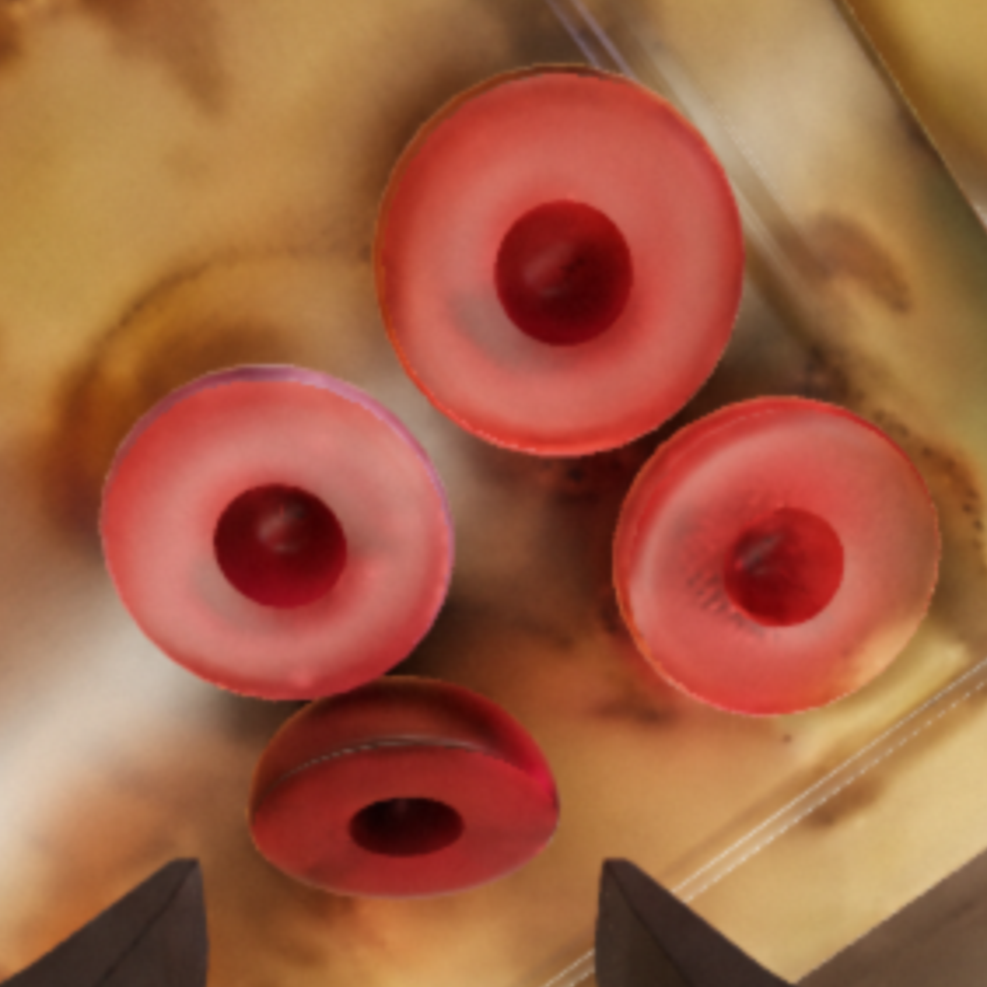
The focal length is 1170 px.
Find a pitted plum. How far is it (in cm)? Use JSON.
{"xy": [397, 803], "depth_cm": 14.0}
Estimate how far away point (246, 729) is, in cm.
14.3
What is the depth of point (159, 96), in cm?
11.4
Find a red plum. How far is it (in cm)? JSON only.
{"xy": [264, 593], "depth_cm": 12.1}
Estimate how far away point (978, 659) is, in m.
0.150
